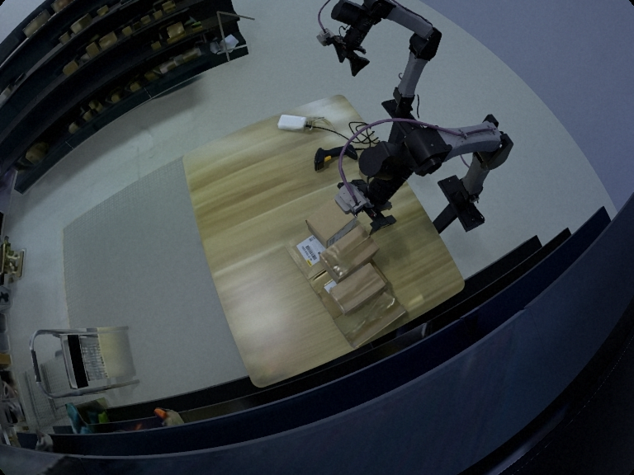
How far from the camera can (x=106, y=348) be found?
1.25 m

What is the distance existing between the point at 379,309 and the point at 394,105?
35.13 inches

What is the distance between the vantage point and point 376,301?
73.0 centimetres

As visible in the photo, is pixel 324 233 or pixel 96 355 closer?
pixel 324 233

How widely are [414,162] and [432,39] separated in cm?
53.8

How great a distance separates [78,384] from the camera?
0.93m

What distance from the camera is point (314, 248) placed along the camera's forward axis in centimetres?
79.8

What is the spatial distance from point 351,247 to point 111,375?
168.2cm

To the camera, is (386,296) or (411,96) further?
(411,96)

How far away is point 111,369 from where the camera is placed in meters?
1.22

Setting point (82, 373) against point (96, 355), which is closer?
point (82, 373)

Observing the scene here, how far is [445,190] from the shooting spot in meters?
0.95

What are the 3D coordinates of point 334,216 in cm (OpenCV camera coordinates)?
(4.9, -5.8, 74.1)

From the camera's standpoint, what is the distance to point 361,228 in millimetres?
717

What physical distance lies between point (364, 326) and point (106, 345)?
163.6 cm

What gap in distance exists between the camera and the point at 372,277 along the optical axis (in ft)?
2.31

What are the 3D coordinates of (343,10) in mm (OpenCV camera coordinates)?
(72, -628, 559)

